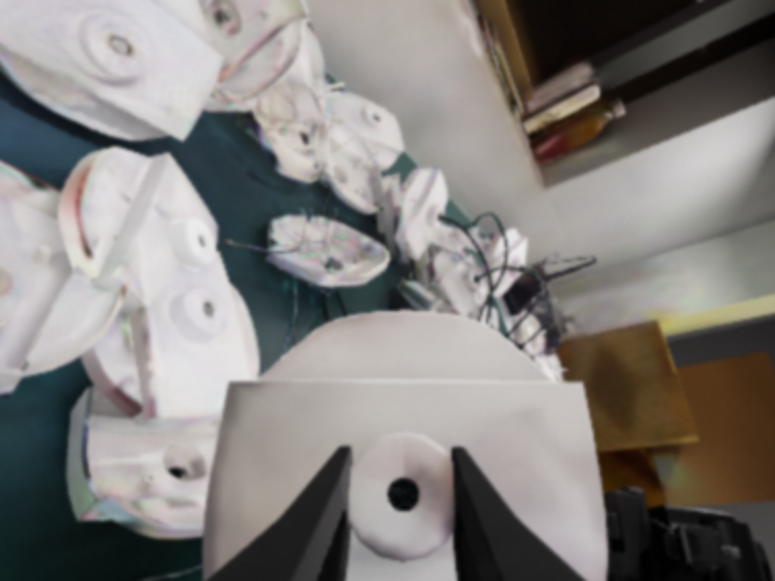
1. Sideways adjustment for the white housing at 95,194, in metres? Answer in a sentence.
The off-center distance of the white housing at 95,194 from the gripper centerline is 0.152 metres left.
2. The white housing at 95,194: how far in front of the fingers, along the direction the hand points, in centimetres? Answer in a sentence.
Along the tool axis, the white housing at 95,194 sits beyond the tool tip by 13.1 centimetres.
